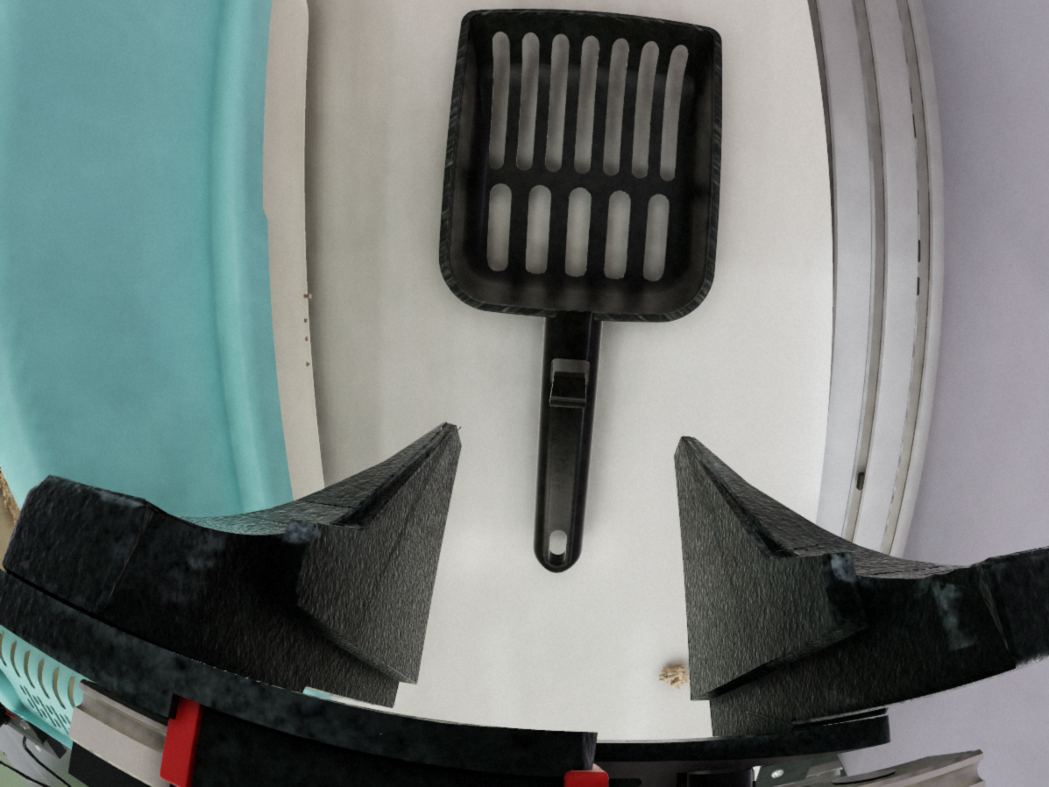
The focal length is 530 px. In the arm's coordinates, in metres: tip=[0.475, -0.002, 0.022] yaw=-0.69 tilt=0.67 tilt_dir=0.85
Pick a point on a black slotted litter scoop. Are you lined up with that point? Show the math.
Black slotted litter scoop: pixel (471, 130)
Going straight down, the gripper lands at: (569, 390)
Error right in the picture: about -0.042 m
Error up in the picture: about 0.094 m
Picture right, in the arm's axes = (cos(yaw), sin(yaw)) = (cos(-0.69), sin(-0.69)) = (0.771, -0.637)
Picture up, in the arm's axes = (-sin(yaw), cos(yaw)) = (0.637, 0.771)
Move = error right * picture right + error up * picture up = -0.042 * (0.771, -0.637) + 0.094 * (0.637, 0.771) = (0.027, 0.099) m
New position = tip + move = (0.475, -0.002) + (0.027, 0.099) = (0.502, 0.097) m
Length of the move = sqrt(0.027^2 + 0.099^2) = 0.103 m
Lined up (within 0.02 m)? 0.103 >= 0.02, so no
